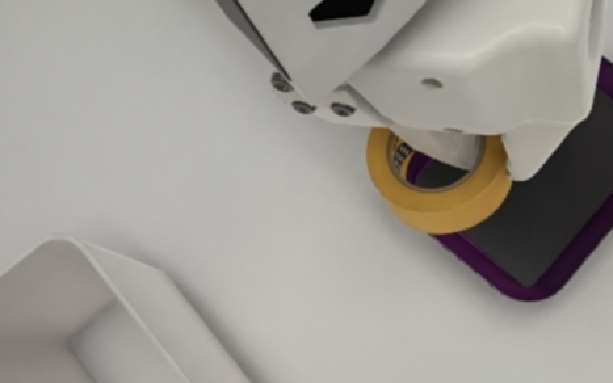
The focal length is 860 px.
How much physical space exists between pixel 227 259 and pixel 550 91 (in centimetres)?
23.4

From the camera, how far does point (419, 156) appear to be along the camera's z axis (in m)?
0.373

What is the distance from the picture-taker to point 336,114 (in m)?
0.194

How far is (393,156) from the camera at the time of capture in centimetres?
25.3

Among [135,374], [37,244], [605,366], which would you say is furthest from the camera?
[135,374]

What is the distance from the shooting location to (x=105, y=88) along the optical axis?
0.402m

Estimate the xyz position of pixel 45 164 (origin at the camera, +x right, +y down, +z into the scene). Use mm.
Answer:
(-118, -12, 400)

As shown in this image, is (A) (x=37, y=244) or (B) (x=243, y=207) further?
(B) (x=243, y=207)

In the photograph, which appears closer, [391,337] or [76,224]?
[391,337]

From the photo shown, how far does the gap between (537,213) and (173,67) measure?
0.577ft

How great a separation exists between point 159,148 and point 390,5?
258 mm

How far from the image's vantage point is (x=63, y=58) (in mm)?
408

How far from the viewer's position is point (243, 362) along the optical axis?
373 millimetres

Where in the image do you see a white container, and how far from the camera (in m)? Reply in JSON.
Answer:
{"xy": [70, 314], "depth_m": 0.359}

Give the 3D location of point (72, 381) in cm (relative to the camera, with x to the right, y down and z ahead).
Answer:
(-9.6, 7.9, 36.1)

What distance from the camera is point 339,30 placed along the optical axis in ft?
0.479

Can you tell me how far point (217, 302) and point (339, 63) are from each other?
242 mm

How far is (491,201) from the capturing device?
246mm
